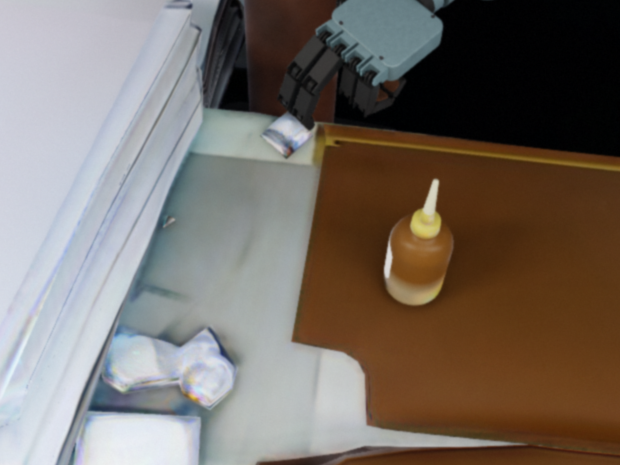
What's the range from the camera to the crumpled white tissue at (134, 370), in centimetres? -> 74.0 centimetres.
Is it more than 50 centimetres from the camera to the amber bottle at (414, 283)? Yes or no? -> Yes.
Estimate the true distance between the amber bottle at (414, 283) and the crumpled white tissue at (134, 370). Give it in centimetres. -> 31.1 centimetres.
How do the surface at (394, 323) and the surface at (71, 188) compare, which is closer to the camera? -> The surface at (71, 188).
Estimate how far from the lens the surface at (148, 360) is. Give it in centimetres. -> 74.3 centimetres.
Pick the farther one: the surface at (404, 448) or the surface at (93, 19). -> The surface at (93, 19).
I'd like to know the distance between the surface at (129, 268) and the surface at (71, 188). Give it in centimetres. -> 13.7 centimetres.
